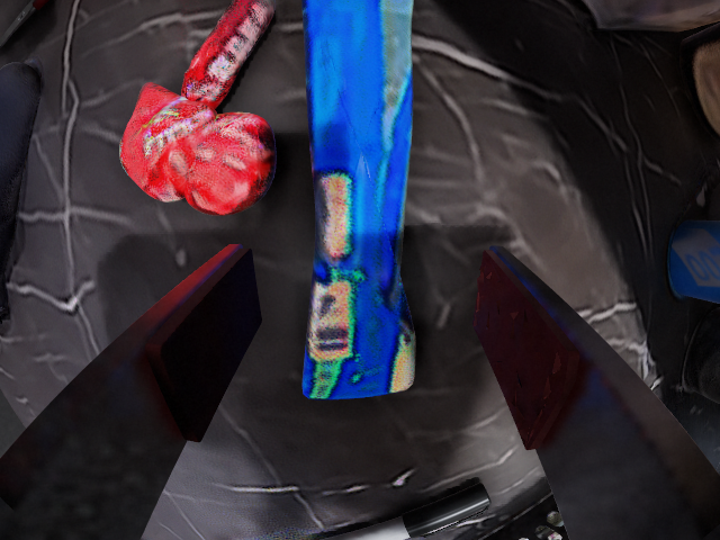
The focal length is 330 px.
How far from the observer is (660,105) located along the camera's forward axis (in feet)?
0.401

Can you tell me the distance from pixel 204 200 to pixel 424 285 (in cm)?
8.5

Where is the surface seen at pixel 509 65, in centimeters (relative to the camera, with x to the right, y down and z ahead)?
(6.5, -8.9, 11.7)

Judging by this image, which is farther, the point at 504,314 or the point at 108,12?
the point at 108,12

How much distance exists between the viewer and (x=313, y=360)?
11.2 centimetres

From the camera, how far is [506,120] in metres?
0.120

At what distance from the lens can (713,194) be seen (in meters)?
0.126

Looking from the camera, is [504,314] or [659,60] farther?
[659,60]

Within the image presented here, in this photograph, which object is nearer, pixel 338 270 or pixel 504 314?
pixel 504 314

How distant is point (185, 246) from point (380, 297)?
7.8 centimetres

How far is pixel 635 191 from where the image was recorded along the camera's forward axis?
0.416 ft

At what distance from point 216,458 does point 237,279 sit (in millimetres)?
113

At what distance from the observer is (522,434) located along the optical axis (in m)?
0.048

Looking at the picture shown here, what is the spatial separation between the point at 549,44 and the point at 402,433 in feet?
0.636

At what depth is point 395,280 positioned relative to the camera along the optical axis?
10.7 cm

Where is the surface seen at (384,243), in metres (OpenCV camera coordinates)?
(0.008, -0.008, 0.105)

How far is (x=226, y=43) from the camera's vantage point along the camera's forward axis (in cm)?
9.3
